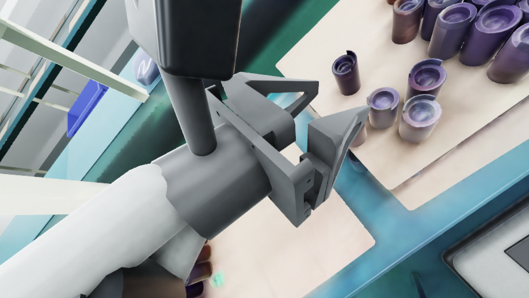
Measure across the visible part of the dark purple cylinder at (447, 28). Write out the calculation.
Real size: about 3.5 cm
Edges: (435, 23), (465, 37)
Apparent size = sqrt((465 - 435)^2 + (37 - 23)^2) = 33 px
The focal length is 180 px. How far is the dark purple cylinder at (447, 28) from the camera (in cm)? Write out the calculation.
Depth = focal length * real size / apparent size = 180 * 3.5 / 33 = 19.1 cm
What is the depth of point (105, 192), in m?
0.075
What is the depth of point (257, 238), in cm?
32.5
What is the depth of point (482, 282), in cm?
55.6
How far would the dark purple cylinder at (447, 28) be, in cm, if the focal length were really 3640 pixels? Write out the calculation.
Depth = focal length * real size / apparent size = 3640 * 3.5 / 33 = 386.1 cm
